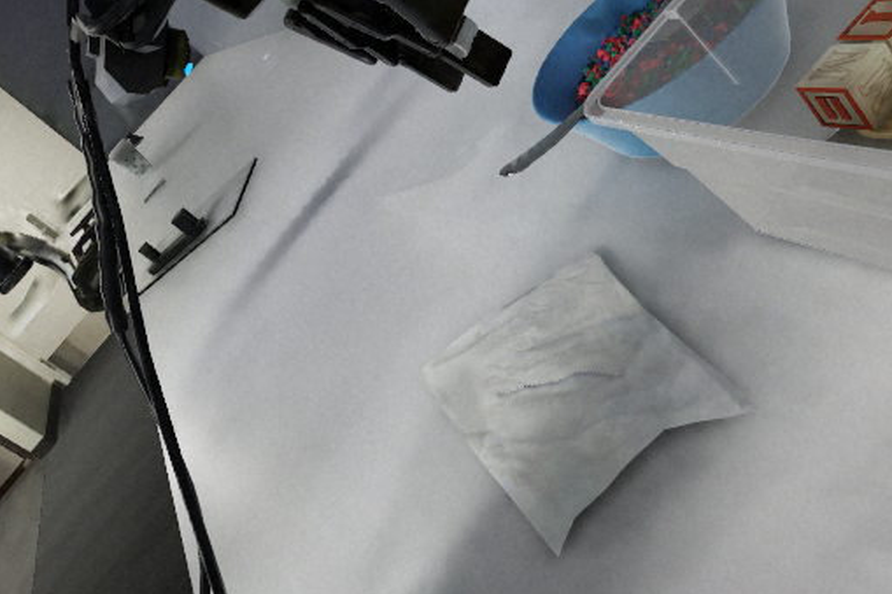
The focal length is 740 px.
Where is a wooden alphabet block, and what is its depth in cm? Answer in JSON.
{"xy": [882, 18], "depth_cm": 36.2}
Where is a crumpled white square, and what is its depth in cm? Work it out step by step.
Position in the image: (547, 412)
Edge pixels: (485, 464), (667, 329)
Apparent size = √((667 - 485)² + (464 - 329)²) = 227 px
Real size ≈ 12.3 cm
Depth = focal length · real size / apparent size = 740 · 12.3 / 227 = 40.1 cm
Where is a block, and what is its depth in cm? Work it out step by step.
Position in the image: (835, 90)
Edge pixels: (823, 53), (886, 116)
Apparent size = √((886 - 823)² + (116 - 53)²) = 89 px
Real size ≈ 4.3 cm
Depth = focal length · real size / apparent size = 740 · 4.3 / 89 = 35.8 cm
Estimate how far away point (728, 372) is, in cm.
34.6
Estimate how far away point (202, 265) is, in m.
1.148
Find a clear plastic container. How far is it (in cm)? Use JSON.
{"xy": [743, 25], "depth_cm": 37.0}
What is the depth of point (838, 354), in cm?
31.2
